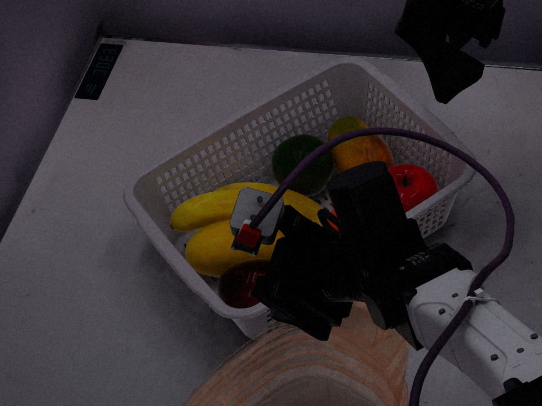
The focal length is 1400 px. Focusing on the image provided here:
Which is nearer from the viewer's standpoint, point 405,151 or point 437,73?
point 437,73

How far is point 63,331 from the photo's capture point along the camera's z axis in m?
1.639

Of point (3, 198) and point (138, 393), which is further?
point (3, 198)

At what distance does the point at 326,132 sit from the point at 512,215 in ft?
1.870

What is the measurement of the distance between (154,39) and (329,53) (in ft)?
0.841

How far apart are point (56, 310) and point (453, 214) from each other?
48.6 cm

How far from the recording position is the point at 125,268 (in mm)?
1688

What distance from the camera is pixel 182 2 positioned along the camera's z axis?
78.27 inches

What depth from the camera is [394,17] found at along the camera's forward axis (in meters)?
1.901

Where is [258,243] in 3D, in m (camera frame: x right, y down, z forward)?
(-0.011, 0.037, 1.250)

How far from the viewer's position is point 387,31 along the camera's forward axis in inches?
75.77

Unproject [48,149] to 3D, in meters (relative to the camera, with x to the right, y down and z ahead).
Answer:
(-0.292, -0.071, 1.843)

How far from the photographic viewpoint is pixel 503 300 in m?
1.573

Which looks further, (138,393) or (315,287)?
(138,393)

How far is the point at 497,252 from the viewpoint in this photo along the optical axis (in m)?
1.619

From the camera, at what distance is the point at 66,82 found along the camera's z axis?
1.942 m

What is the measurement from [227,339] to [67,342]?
0.189 m
